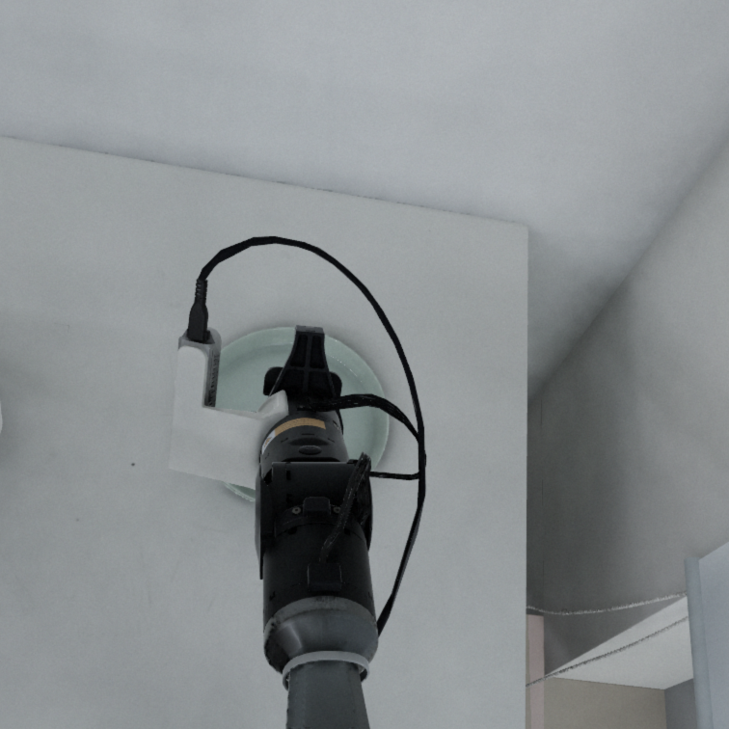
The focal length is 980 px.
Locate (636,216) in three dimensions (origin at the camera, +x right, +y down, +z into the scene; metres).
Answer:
(0.294, -0.160, 1.054)

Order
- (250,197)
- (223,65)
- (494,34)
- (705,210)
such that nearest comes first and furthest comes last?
1. (494,34)
2. (223,65)
3. (705,210)
4. (250,197)

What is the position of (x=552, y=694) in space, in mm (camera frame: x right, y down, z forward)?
(236, 416, 1230)

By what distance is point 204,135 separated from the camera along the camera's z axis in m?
0.996

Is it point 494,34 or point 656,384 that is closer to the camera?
point 494,34

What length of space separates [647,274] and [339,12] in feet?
1.531

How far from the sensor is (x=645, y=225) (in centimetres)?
106.6

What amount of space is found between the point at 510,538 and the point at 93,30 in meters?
0.601

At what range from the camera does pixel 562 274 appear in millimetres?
1163

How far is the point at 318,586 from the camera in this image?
0.471 m

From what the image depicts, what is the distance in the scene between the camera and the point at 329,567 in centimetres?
47.7

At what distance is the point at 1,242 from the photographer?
0.964 m

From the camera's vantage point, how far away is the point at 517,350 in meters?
1.004

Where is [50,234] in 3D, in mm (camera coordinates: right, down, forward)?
(-314, -130, 977)

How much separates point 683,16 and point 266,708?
0.670 meters

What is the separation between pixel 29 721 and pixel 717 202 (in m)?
0.766

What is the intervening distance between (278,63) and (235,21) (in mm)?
57

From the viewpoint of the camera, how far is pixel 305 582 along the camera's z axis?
477 mm

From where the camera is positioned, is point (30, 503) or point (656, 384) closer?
point (30, 503)

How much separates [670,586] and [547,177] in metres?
0.424

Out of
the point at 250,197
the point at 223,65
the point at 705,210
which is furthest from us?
the point at 250,197

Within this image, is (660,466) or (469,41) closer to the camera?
(469,41)

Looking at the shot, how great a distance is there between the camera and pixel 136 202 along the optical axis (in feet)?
3.316
